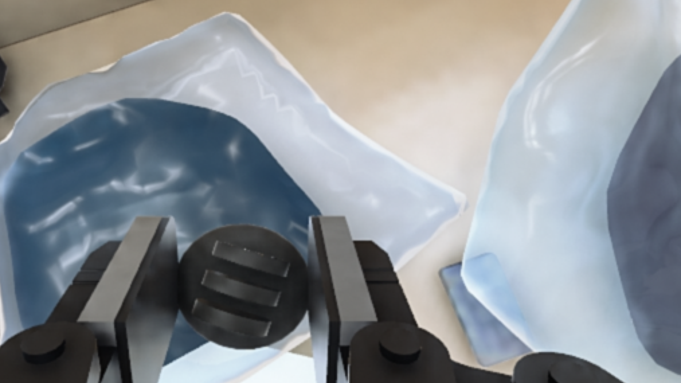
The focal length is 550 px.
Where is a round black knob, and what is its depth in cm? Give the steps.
Pixel: (229, 273)
Opposite edges: (243, 224), (243, 349)
Size in pixels = 349 − 224 = 125 px
Actual size ≈ 2.5 cm
Depth = focal length × actual size ÷ size in pixels = 550 × 2.5 ÷ 125 = 11.0 cm
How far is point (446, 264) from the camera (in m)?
0.179
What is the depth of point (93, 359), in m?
0.066
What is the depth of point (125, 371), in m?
0.077
